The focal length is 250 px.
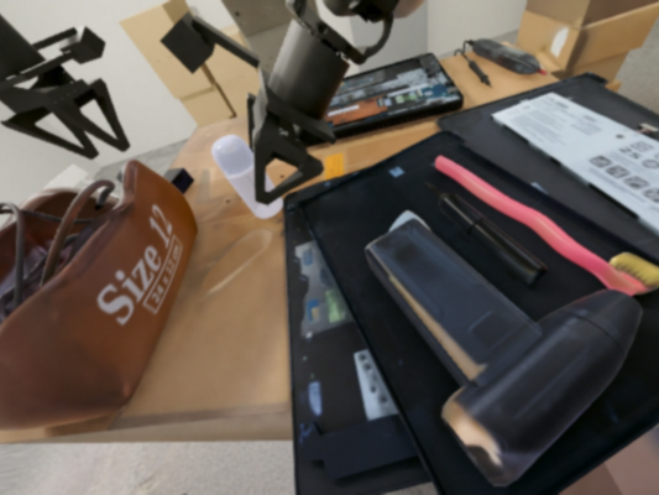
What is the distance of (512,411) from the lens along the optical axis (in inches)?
4.07

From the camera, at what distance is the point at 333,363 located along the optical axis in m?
0.189

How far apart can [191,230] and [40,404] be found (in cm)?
20.3

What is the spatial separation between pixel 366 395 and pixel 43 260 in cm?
34.3

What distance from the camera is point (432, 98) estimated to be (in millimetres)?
363

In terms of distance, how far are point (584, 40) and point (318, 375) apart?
1.882 meters

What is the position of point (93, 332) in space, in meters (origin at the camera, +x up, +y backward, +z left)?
(-0.063, -0.205, 0.172)

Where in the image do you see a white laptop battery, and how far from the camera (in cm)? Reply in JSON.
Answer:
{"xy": [586, 139], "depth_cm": 23.7}

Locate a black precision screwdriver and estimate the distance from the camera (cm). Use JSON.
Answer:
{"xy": [521, 258], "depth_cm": 16.1}

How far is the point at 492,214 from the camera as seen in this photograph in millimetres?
209

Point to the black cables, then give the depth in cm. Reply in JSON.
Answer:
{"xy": [21, 281], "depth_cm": 21.7}

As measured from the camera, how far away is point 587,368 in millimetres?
104

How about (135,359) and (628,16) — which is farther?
(628,16)

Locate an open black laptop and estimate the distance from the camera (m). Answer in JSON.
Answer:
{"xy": [418, 95], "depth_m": 0.375}

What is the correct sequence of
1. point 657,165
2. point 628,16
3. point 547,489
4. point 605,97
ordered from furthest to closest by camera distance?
point 628,16
point 605,97
point 657,165
point 547,489

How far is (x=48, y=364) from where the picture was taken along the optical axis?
0.181 m

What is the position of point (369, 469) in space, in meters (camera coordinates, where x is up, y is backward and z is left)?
(-0.130, -0.146, -0.025)

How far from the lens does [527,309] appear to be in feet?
0.517

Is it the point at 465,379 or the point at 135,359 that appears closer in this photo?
the point at 465,379

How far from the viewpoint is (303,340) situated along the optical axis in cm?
20.7

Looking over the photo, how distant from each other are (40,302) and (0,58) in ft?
0.910

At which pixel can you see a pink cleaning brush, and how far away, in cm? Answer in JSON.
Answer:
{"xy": [641, 272], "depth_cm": 13.6}
